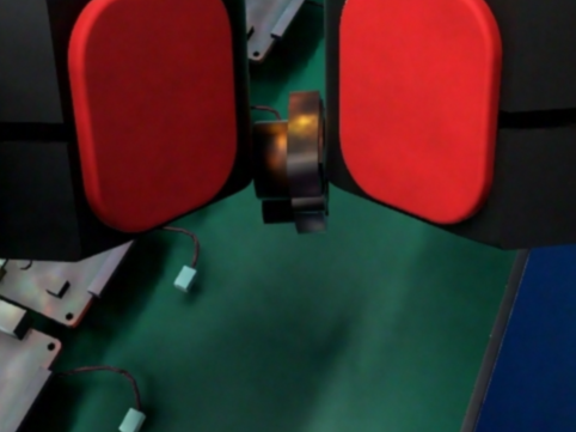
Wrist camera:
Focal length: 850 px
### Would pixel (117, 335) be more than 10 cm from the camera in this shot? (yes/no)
yes

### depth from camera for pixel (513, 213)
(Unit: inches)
Pixel (513, 213) sits about 4.6 in away.

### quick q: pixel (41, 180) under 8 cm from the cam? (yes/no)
no

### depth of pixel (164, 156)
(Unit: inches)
4.9 in or so.

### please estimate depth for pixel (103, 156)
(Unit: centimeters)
Depth: 11.6 cm.

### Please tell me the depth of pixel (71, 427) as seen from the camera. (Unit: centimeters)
That's 19.3 cm.

